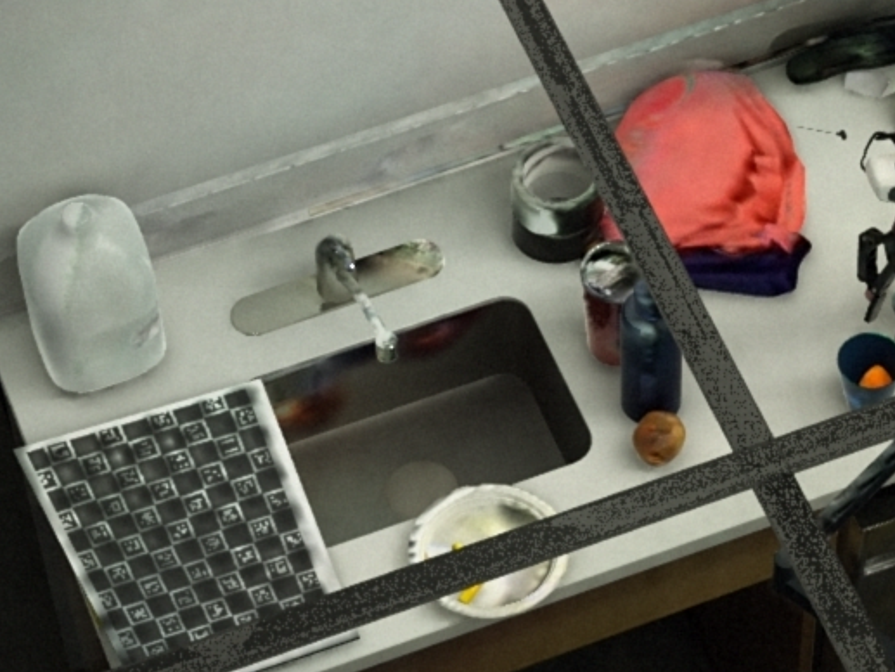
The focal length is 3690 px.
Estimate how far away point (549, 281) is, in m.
4.45
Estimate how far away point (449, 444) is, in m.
4.49
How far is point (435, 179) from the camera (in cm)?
454.0
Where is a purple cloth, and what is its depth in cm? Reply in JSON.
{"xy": [708, 272], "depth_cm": 442.4}
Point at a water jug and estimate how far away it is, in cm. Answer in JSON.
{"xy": [78, 321], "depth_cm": 423.4}
